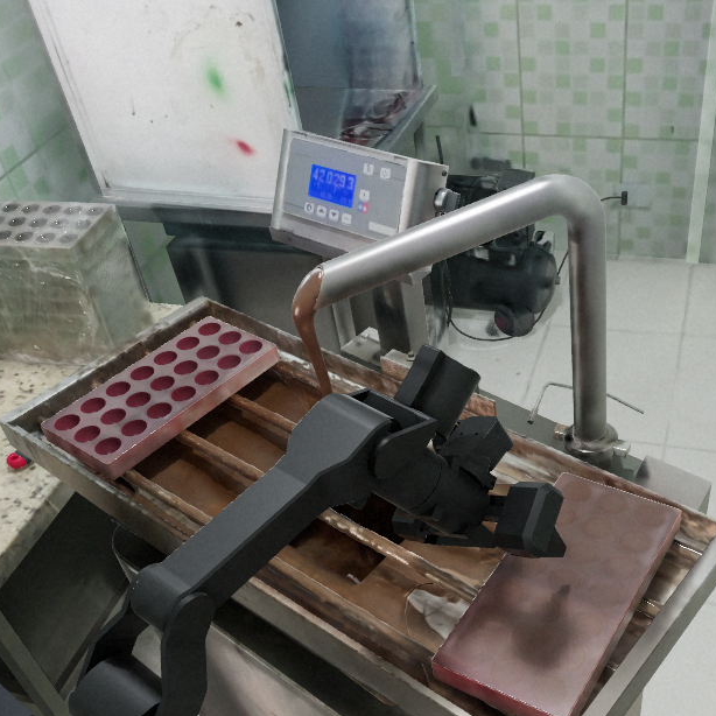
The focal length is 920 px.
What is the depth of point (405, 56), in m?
2.323
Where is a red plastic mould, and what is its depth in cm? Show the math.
Position in the image: (562, 620)
Edges: (499, 562), (624, 630)
Apparent size = sqrt((624 - 499)^2 + (630 - 562)^2) = 142 px
Physical size ≈ 13.7 cm
Distance = focal length * physical size / apparent size = 920 * 13.7 / 142 = 88.8 cm
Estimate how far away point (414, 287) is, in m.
1.258
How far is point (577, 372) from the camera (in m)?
1.040
